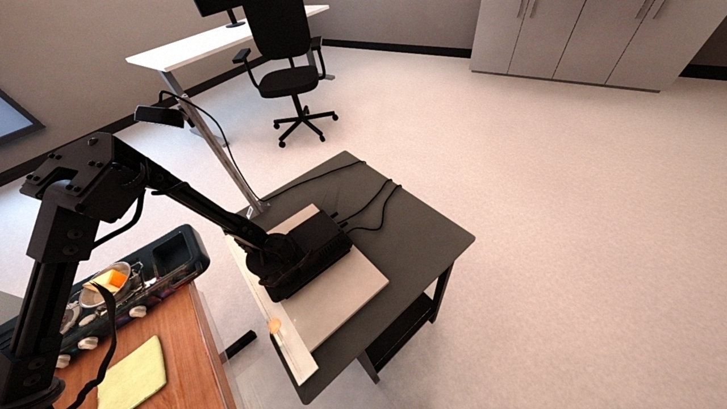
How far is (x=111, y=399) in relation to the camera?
0.430 m

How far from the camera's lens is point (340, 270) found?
21.59 inches

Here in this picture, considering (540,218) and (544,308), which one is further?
(540,218)

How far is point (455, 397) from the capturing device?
0.901 m

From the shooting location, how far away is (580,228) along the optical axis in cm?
129.7

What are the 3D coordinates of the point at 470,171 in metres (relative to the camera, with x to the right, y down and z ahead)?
(0.746, -0.232, 1.689)

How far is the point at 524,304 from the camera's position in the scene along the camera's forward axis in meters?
1.082

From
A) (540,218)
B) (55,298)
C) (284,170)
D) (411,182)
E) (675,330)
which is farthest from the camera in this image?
(284,170)

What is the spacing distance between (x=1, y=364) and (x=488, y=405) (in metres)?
1.171

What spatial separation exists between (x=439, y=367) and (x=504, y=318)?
1.165 ft

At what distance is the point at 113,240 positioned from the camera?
1.661 m

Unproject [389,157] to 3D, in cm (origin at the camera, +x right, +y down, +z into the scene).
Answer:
(20.7, -37.2, 190.3)

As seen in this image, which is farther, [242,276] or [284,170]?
[284,170]

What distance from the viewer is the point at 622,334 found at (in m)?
0.967

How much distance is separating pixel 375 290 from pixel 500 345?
0.824m

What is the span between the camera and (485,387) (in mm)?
910

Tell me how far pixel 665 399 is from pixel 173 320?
1.538 m
